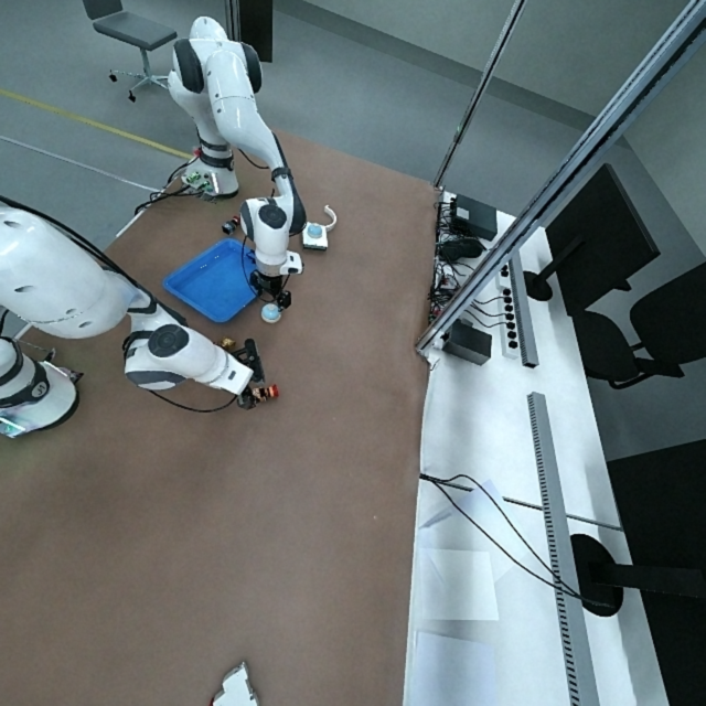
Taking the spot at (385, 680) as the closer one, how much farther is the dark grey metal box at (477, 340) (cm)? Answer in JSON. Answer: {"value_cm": 50.7}
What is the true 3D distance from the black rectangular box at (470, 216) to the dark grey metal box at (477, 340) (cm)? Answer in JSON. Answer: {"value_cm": 82.9}
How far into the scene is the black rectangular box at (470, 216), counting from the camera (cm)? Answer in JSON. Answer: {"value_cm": 164.7}
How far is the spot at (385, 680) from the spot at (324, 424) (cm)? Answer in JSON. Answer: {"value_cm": 58.9}
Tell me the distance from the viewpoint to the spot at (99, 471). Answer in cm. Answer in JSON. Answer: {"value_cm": 75.4}
